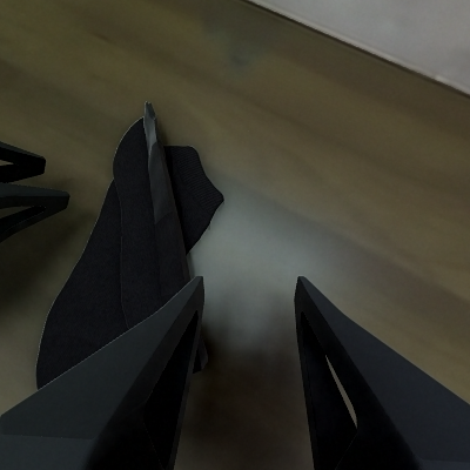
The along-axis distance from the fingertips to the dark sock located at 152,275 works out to 4.8 centimetres.
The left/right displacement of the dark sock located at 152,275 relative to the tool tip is 6.8 centimetres to the left.
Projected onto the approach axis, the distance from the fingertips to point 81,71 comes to 18.6 centimetres.
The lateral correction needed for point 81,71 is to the left.
